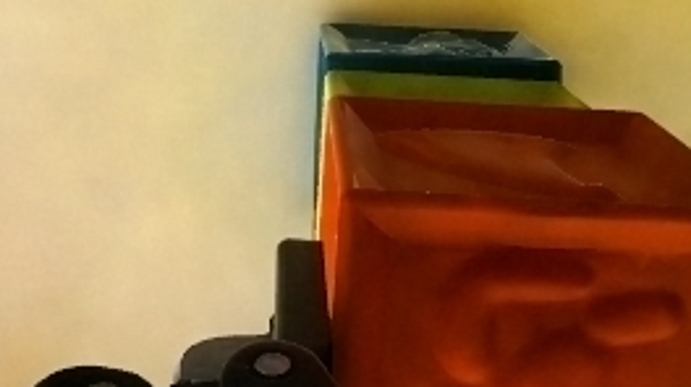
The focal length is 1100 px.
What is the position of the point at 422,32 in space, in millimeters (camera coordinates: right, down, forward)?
(21, -44, 297)

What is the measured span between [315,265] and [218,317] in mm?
170

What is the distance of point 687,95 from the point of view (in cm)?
30.8

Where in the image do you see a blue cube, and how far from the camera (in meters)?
[391, 40], 0.294 meters

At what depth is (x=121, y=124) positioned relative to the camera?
30.5 cm

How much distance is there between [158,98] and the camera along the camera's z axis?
0.994 ft

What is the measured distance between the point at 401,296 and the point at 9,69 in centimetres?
19.2

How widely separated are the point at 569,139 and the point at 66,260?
18.0 cm

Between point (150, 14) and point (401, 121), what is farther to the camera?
point (150, 14)

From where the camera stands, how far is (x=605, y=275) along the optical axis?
14.2 centimetres

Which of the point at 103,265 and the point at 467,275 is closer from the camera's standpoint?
the point at 467,275

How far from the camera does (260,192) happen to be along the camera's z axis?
1.023 feet

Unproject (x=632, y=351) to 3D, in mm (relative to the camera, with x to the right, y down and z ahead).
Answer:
(37, 20, 146)

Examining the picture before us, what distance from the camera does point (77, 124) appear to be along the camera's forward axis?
0.304m

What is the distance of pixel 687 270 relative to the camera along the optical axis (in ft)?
0.469

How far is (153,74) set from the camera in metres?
0.301

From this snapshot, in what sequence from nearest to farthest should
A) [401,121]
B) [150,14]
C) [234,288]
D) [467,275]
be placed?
[467,275], [401,121], [150,14], [234,288]

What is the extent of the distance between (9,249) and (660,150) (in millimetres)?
206
